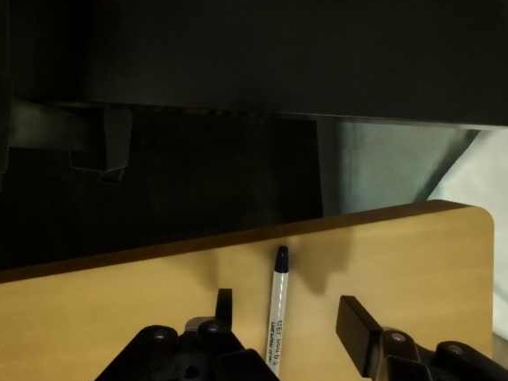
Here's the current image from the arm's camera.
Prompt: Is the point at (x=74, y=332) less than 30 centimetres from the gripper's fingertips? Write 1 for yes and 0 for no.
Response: 1

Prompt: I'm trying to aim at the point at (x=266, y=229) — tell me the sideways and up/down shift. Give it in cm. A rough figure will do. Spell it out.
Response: Left by zero centimetres; up by three centimetres

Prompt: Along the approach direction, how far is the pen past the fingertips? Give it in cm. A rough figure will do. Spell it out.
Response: One centimetre

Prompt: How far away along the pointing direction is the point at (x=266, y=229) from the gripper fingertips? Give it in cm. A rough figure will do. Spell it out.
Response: Five centimetres

